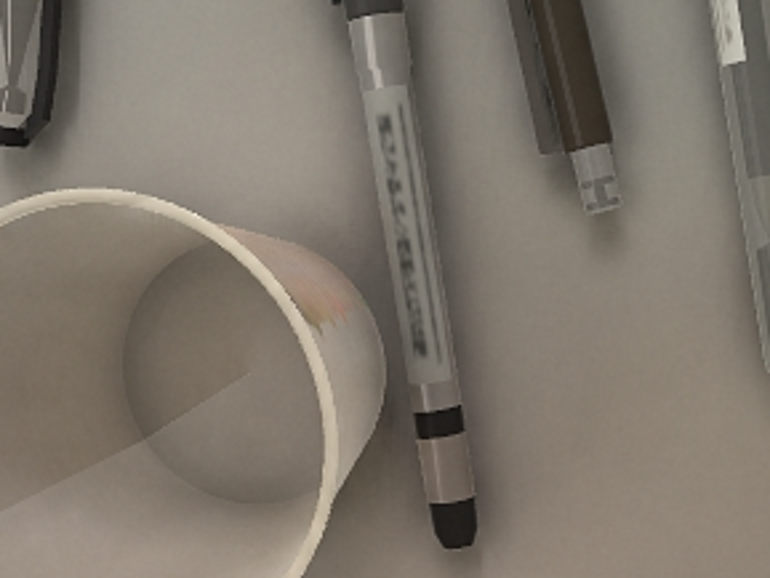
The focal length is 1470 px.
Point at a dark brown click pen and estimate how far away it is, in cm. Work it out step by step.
Location: (587, 126)
Opposite edges: (522, 70), (593, 55)
Span in the image = √((593 − 522)² + (70 − 55)²) = 73 px
Real span ≈ 1.2 cm
Distance = focal length × real span ÷ span in the image = 1470 × 1.2 ÷ 73 = 24.2 cm
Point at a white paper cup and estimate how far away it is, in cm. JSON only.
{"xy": [62, 379], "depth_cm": 26.0}
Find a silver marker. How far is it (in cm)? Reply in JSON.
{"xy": [416, 291], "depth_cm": 25.9}
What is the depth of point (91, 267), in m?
0.249
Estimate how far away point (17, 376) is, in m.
0.246
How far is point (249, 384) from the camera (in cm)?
27.5
